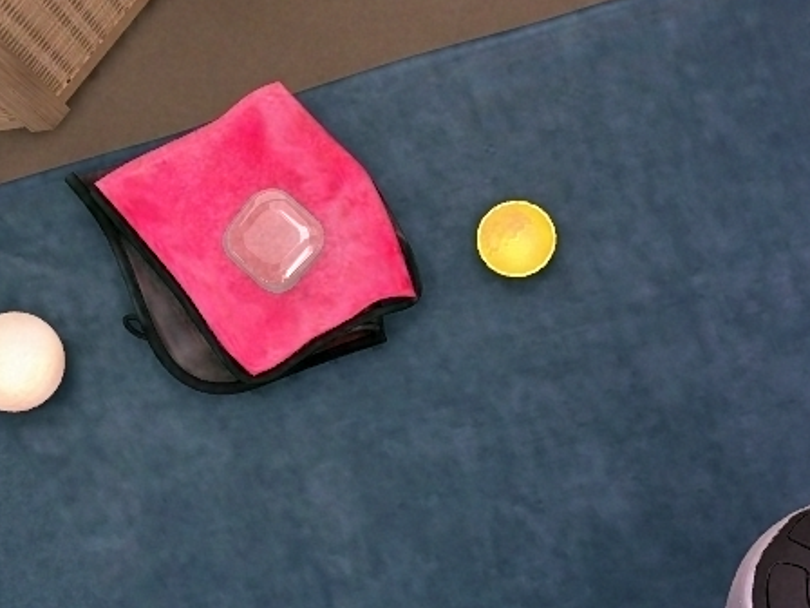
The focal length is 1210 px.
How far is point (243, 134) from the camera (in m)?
0.769
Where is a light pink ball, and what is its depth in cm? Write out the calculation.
Pixel: (2, 344)
Edge pixels: (14, 311), (14, 410)
Apparent size = 410 - 311 = 99 px
Physical size ≈ 6.1 cm
Depth = focal length * physical size / apparent size = 1210 * 6.1 / 99 = 74.6 cm
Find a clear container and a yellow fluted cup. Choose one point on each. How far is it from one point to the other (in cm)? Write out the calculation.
Clear container: pixel (277, 245), depth ≈ 72.1 cm
Yellow fluted cup: pixel (523, 239), depth ≈ 74.9 cm
Gap across the image ≈ 15.3 cm
Depth gap = 74.9 - 72.1 = 2.8 cm
Straight-line distance = sqrt(gap across the image^2 + depth gap^2) = sqrt(15.3^2 + 2.8^2) = 15.6 cm
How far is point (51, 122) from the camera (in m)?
1.611
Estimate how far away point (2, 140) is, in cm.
164.4
